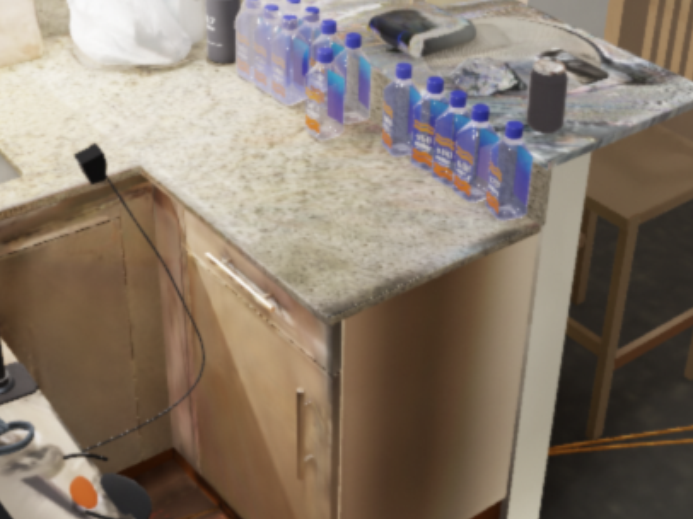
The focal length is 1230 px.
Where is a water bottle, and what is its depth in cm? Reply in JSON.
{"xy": [323, 111], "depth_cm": 235.6}
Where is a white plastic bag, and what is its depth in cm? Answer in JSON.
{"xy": [140, 19], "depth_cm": 254.0}
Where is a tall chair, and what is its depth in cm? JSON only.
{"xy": [618, 185], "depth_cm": 274.6}
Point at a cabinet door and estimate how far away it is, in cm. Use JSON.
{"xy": [279, 475], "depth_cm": 232.9}
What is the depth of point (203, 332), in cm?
238.5
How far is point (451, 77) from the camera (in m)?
2.369
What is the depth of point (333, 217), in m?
2.166
